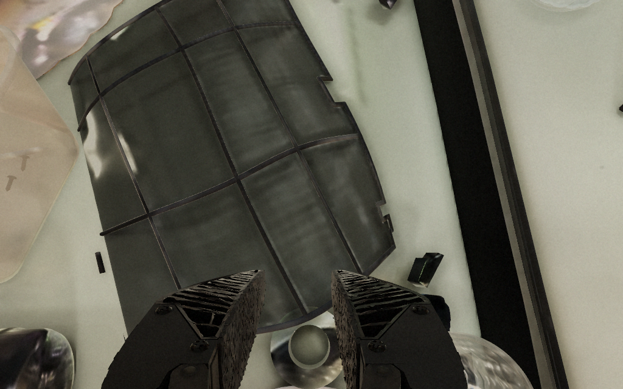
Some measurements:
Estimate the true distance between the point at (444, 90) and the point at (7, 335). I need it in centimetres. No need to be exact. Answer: 36 cm
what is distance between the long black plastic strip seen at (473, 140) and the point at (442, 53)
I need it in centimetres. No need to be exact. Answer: 9 cm
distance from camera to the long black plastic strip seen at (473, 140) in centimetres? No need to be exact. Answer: 29 cm
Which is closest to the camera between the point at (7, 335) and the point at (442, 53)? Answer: the point at (7, 335)
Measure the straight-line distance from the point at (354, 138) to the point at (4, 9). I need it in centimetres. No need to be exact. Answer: 36 cm
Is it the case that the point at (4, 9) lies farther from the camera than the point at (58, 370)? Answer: yes
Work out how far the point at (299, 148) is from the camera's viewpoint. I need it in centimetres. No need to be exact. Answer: 29 cm
